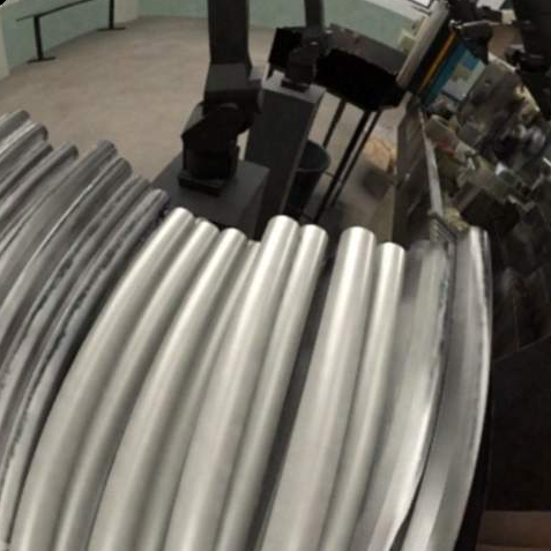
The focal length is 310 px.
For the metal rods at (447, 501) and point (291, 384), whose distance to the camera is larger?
point (291, 384)
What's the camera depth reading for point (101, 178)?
about 0.113 metres
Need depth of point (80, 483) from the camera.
about 0.063 metres
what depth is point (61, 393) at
about 0.073 metres
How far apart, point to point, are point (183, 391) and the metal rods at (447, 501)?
about 0.081 metres
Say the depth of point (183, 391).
about 0.088 metres
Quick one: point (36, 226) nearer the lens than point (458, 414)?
no
